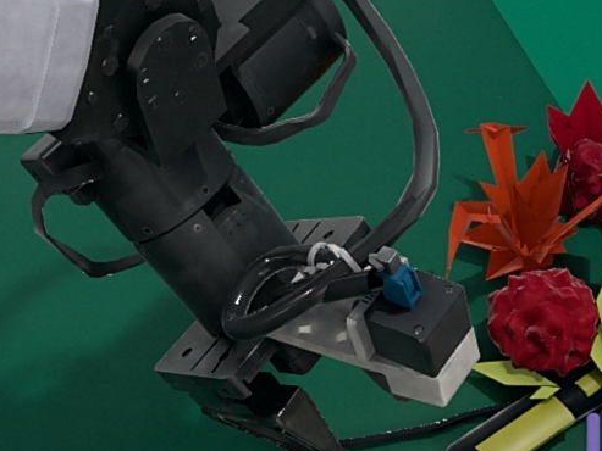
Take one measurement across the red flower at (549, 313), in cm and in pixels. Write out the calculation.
True size ≈ 7.0 cm
Opposite edges: (549, 385), (550, 269)
Size in pixels = √((550 − 549)² + (385 − 269)²) = 116 px
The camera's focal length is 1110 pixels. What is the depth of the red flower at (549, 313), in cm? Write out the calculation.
Depth = focal length × true size / size in pixels = 1110 × 7.0 / 116 = 67.0 cm
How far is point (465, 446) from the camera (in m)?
0.604
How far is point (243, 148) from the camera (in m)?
0.748
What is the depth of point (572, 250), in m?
0.708
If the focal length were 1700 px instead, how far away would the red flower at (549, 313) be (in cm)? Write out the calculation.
Depth = focal length × true size / size in pixels = 1700 × 7.0 / 116 = 102.6 cm
